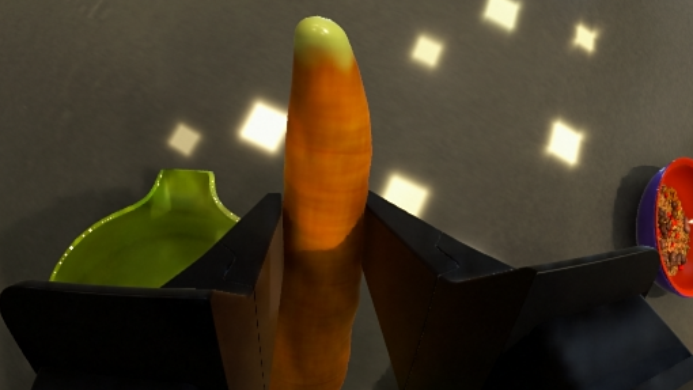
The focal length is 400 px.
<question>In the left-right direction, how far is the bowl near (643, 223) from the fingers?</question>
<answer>Laterally, the bowl near (643, 223) lies away from the gripper tips by 319 mm to the right.</answer>
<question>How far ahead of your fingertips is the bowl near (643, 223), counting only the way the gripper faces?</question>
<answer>The forward offset of the bowl near (643, 223) from the gripper's fingertips along the approach axis is 106 mm.</answer>
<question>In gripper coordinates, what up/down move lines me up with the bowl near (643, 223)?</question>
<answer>The up/down offset of the bowl near (643, 223) from the tool axis, in the end effector's frame, is 96 mm down.</answer>
